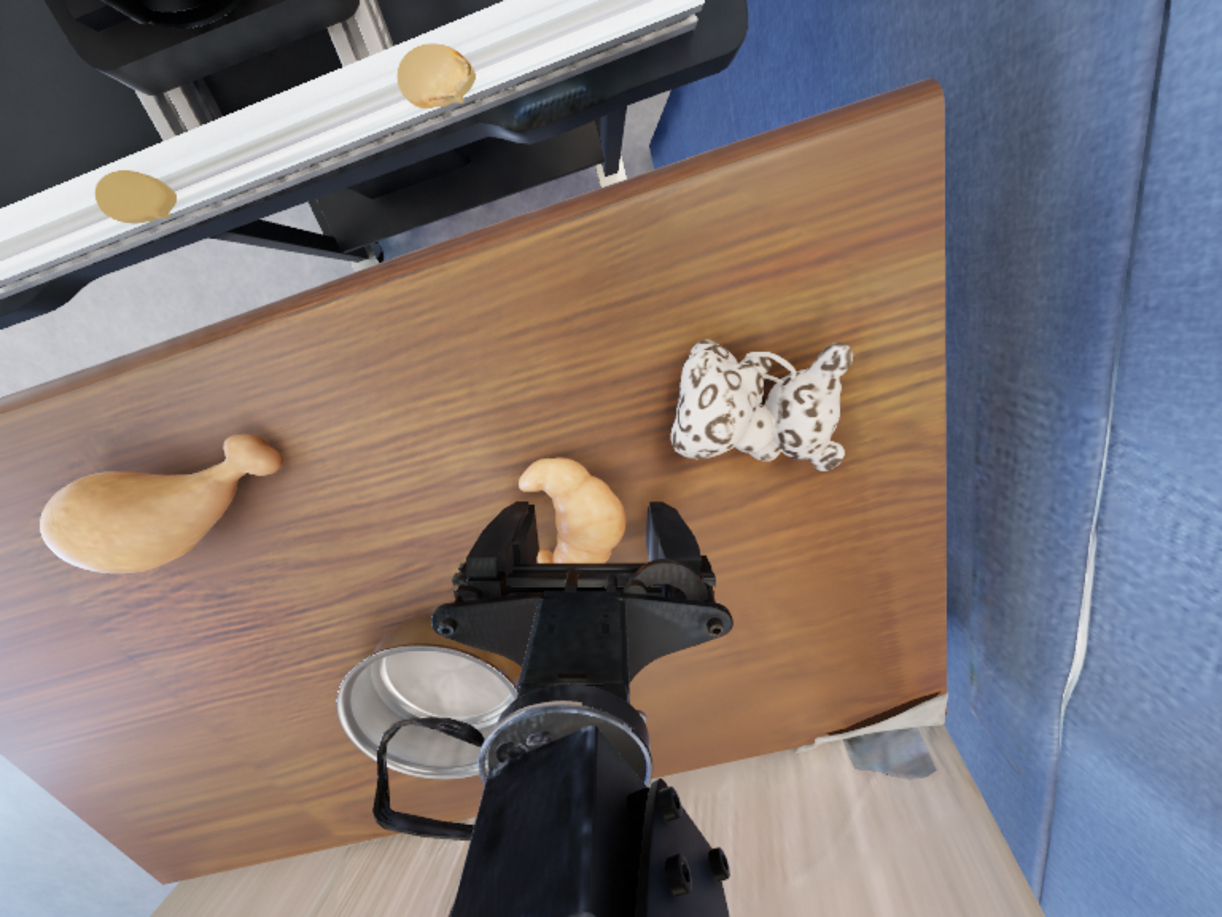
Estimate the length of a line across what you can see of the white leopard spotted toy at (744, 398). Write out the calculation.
Real size ≈ 6.3 cm
Edges: (679, 393), (839, 407)
Size in pixels = √((839 - 679)² + (407 - 393)²) = 161 px
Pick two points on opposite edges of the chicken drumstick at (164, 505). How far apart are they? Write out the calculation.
Real size ≈ 3.9 cm
Edges: (156, 474), (178, 556)
Size in pixels = √((178 - 156)² + (556 - 474)²) = 85 px
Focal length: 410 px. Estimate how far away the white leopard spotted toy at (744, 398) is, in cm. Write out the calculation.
Distance = focal length · real size / size in pixels = 410 · 6.3 / 161 = 16.0 cm
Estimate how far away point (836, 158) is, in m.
0.159
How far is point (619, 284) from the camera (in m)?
0.173
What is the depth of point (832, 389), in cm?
16.1
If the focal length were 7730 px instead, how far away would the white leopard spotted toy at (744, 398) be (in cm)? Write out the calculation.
Distance = focal length · real size / size in pixels = 7730 · 6.3 / 161 = 302.5 cm
